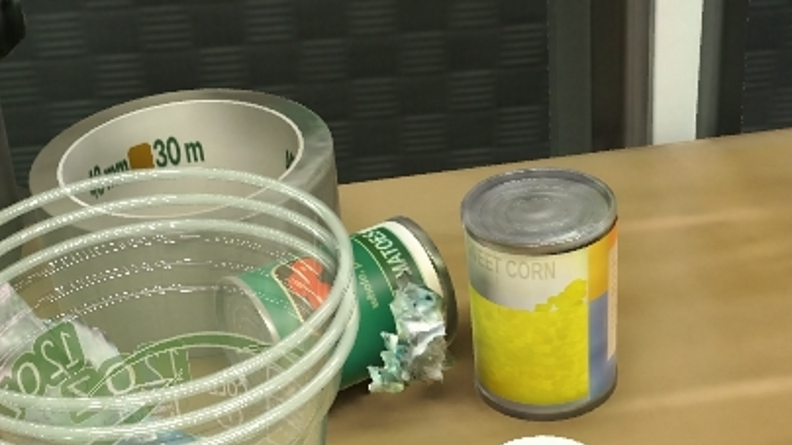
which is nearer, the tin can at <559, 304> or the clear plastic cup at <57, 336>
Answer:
the clear plastic cup
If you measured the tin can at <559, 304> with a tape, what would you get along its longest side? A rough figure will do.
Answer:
~8 cm
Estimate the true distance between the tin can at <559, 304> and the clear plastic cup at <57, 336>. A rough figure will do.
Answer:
~15 cm
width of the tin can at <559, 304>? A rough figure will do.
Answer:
~4 cm
